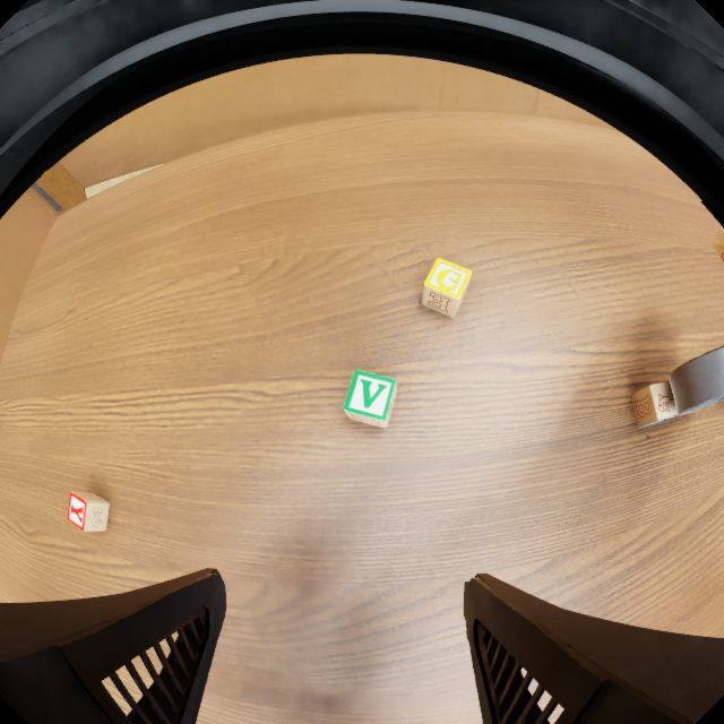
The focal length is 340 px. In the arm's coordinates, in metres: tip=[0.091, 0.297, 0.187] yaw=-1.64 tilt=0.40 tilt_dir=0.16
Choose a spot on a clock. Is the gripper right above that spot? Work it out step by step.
Clock: pixel (706, 375)
Where the gripper would land: (376, 529)
Offset right in the picture ≈ 0.230 m
Offset up in the picture ≈ 0.075 m
Picture right, in the arm's axes = (cos(yaw), sin(yaw)) = (cos(-1.64), sin(-1.64)) = (-0.069, -0.998)
Picture up, in the arm's axes = (-sin(yaw), cos(yaw)) = (0.998, -0.069)
Move = offset right * picture right + offset up * picture up = 0.230 * (-0.069, -0.998) + 0.075 * (0.998, -0.069) = (0.059, -0.235) m
Goal = tip + move = (0.091, 0.297) + (0.059, -0.235) = (0.150, 0.062) m
Distance to move = sqrt(0.059^2 + (-0.235)^2) = 0.242 m
Lined up (within 0.02 m)? 0.242 >= 0.02, so no
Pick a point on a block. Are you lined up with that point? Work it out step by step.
Block: pixel (89, 507)
Where the gripper would land: (376, 529)
Offset right in the picture ≈ -0.248 m
Offset up in the picture ≈ -0.011 m, ignoring height (the point only appears above the landing spot because of the viewpoint)
Picture right, in the arm's axes = (cos(yaw), sin(yaw)) = (cos(-1.64), sin(-1.64)) = (-0.069, -0.998)
Picture up, in the arm's axes = (-sin(yaw), cos(yaw)) = (0.998, -0.069)
Move = offset right * picture right + offset up * picture up = -0.248 * (-0.069, -0.998) + (-0.011) * (0.998, -0.069) = (0.006, 0.248) m
Goal = tip + move = (0.091, 0.297) + (0.006, 0.248) = (0.097, 0.545) m
Distance to move = sqrt(0.006^2 + 0.248^2) = 0.248 m
Lined up (within 0.02 m)? 0.248 >= 0.02, so no
